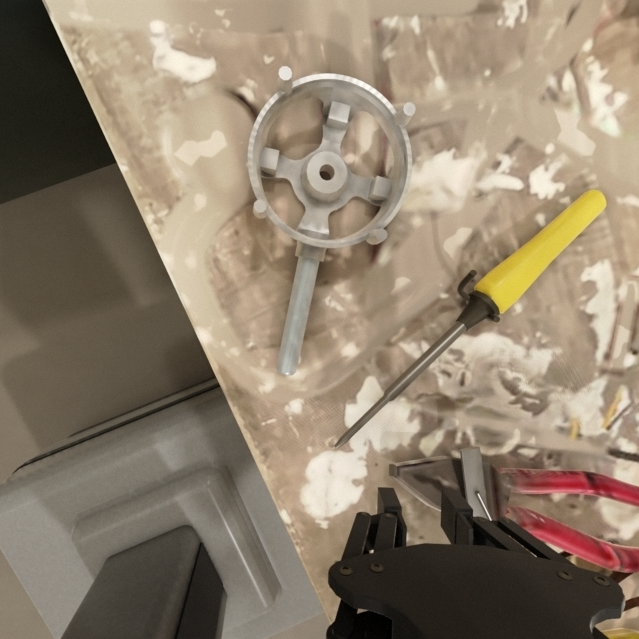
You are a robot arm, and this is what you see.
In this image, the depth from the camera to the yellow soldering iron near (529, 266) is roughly 222 millimetres.
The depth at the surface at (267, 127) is 190 millimetres.
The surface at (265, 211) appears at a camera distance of 180 millimetres.
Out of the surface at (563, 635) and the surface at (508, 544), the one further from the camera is the surface at (508, 544).
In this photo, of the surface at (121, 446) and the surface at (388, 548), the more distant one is the surface at (121, 446).
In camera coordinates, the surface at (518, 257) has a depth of 224 millimetres.
